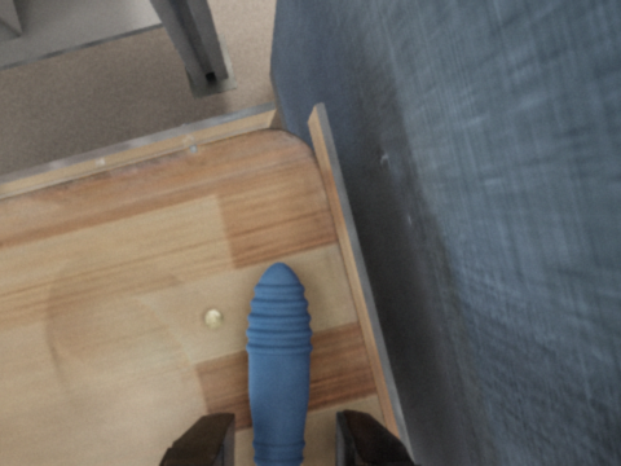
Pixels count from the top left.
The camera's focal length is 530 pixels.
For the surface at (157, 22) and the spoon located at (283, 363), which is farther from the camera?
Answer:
the surface at (157, 22)
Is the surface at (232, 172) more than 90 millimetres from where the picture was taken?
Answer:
yes
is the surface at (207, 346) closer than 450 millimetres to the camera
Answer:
yes
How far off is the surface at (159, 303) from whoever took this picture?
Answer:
199 millimetres
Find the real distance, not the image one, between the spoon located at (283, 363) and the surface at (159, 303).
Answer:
53 millimetres
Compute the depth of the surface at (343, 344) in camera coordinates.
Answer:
205 millimetres
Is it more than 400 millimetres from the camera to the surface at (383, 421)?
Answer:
no
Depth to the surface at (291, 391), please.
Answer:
186 millimetres
